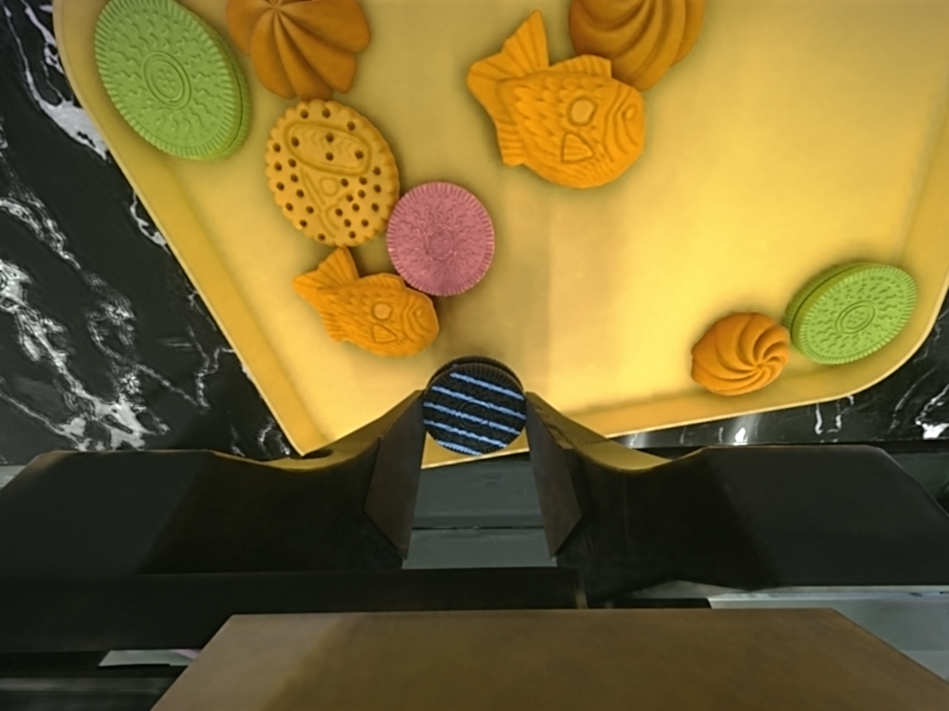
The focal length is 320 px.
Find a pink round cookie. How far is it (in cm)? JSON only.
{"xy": [452, 236], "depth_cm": 13.2}
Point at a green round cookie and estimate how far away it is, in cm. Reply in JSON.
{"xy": [176, 82], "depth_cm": 11.2}
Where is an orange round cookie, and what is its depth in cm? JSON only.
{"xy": [351, 177], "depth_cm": 12.1}
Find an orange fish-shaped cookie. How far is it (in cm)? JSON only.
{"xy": [560, 110], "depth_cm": 10.7}
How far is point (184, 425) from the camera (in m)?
0.194
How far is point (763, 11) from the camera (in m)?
0.107
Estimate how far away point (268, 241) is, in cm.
14.3
